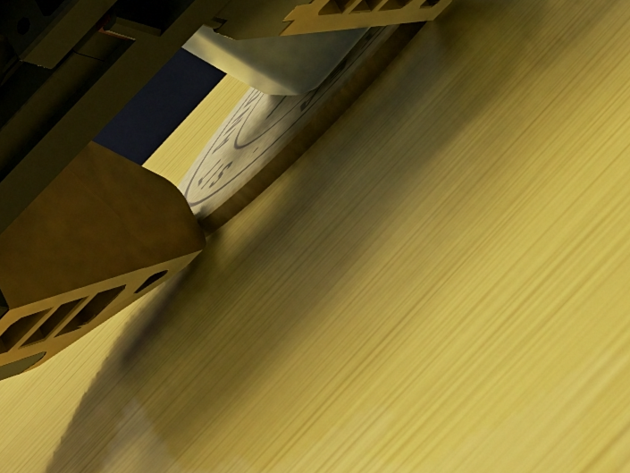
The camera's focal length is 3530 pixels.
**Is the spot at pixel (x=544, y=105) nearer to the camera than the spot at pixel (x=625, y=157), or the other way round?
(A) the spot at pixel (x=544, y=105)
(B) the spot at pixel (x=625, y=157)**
(B) the spot at pixel (x=625, y=157)

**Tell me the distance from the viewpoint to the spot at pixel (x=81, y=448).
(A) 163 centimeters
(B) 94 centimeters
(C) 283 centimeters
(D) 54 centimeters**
(D) 54 centimeters

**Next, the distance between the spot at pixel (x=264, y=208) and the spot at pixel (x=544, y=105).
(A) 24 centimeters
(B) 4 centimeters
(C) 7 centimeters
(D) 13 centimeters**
(D) 13 centimeters

